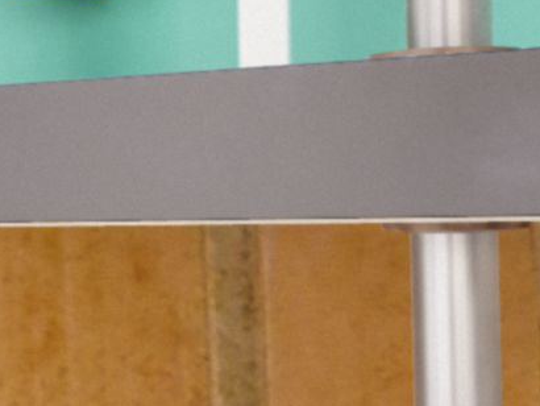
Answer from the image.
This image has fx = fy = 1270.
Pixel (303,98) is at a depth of twenty centimetres.
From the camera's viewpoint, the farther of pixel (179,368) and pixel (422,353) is pixel (179,368).
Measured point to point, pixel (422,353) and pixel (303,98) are five centimetres apart.
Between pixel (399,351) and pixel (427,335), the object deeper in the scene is pixel (399,351).
